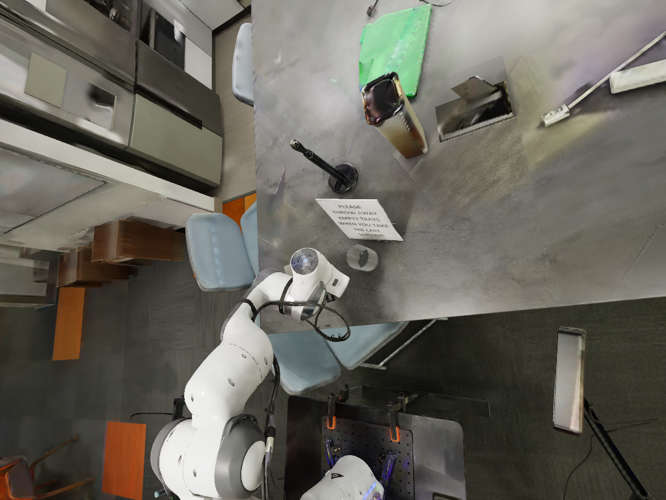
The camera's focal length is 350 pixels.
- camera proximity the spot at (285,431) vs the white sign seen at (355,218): the white sign seen at (355,218)
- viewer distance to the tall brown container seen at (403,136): 41 in
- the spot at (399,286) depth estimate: 44 in
